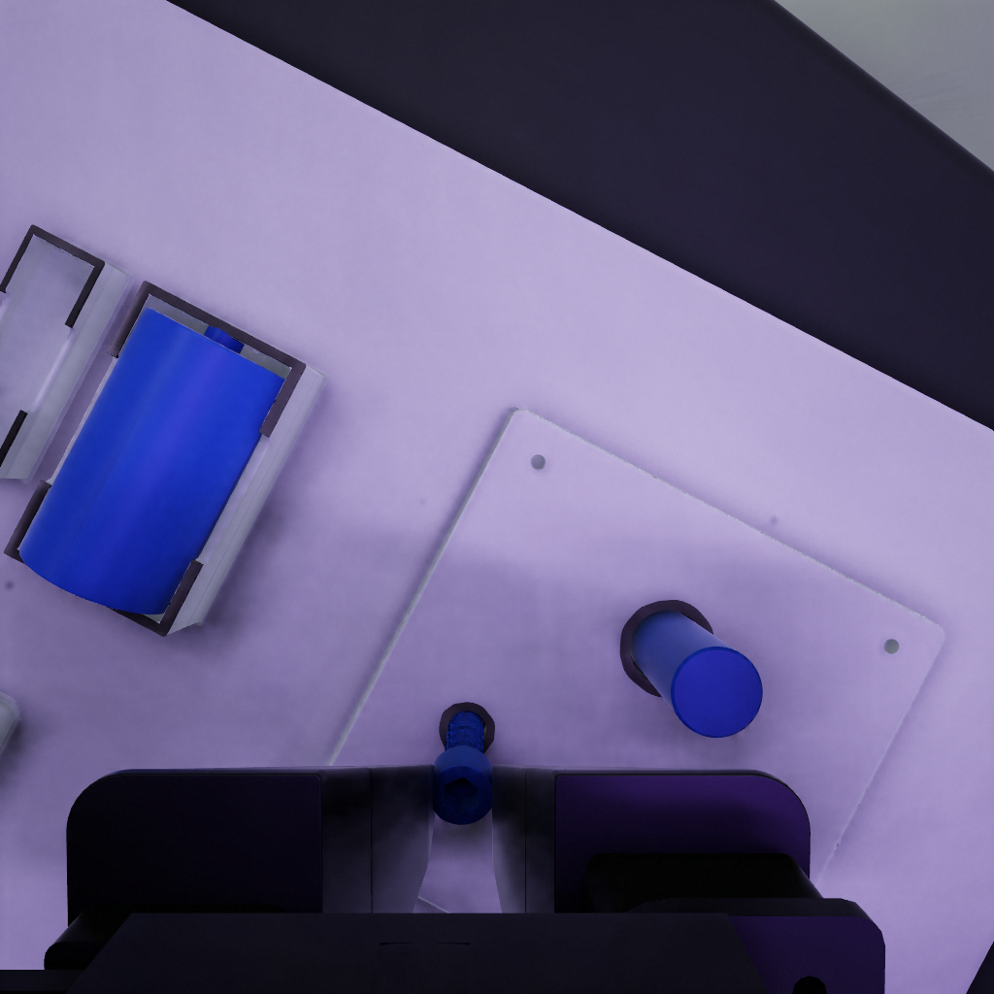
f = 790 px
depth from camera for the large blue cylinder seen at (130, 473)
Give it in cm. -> It's roughly 15.6cm from the lens.
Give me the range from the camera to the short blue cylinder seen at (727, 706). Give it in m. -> Roughly 0.139m.
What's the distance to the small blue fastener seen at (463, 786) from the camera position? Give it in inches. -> Close to 6.2in.
